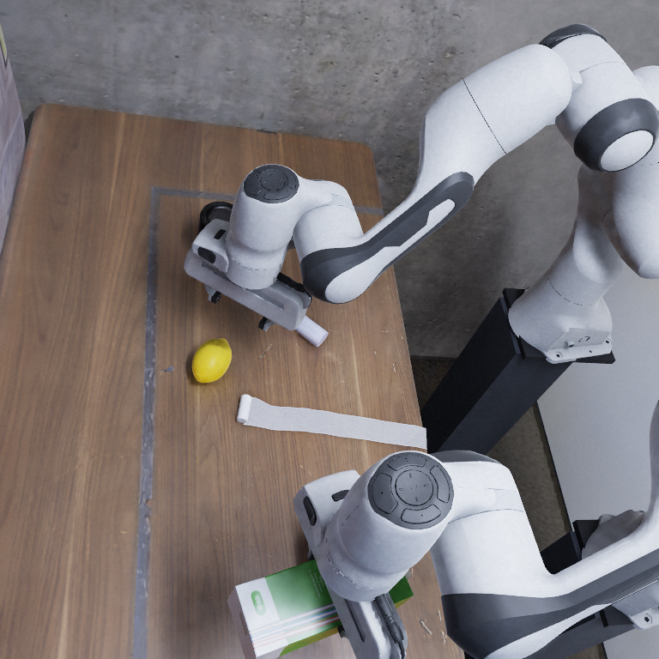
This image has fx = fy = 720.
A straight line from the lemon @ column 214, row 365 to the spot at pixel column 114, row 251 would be 0.33 m long.
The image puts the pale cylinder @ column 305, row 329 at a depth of 1.29 m.
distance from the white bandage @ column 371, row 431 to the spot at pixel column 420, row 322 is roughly 1.11 m
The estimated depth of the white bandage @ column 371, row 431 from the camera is 1.23 m.
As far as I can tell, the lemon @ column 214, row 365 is 1.17 m from the camera.
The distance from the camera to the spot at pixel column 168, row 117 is 1.57 m.
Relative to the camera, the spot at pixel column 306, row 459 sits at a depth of 1.17 m.
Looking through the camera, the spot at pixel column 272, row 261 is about 1.00 m away.
